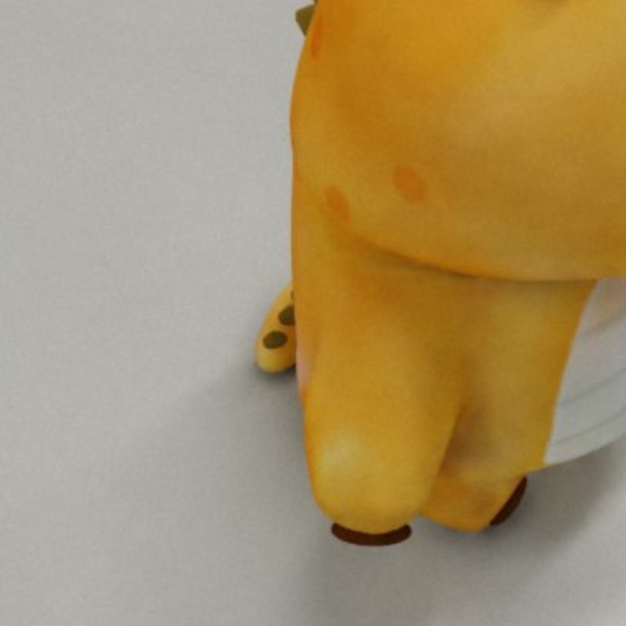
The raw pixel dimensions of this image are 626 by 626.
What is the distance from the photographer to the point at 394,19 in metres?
0.23

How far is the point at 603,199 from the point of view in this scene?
219 mm

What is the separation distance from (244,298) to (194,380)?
0.04 metres

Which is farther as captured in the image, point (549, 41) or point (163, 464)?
point (163, 464)

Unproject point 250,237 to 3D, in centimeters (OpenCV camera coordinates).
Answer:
(-2.6, -3.1, 44.0)

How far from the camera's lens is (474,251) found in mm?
243

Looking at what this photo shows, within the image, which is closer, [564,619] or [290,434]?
[564,619]

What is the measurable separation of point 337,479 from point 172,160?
22.0 centimetres

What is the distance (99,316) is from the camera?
1.396ft

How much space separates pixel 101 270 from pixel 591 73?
10.68 inches

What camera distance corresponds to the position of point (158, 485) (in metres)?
0.39

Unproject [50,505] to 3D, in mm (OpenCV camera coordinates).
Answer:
(-97, 72, 387)

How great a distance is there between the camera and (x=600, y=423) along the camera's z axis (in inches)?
12.33

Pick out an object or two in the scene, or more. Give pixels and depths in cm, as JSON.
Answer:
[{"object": "orange toy dinosaur", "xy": [502, 323], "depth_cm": 28.8}]

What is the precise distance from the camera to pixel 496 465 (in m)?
0.32

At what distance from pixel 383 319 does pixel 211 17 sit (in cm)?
27.1

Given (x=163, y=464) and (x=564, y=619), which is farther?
(x=163, y=464)

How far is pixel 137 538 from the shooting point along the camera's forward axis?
1.244 feet
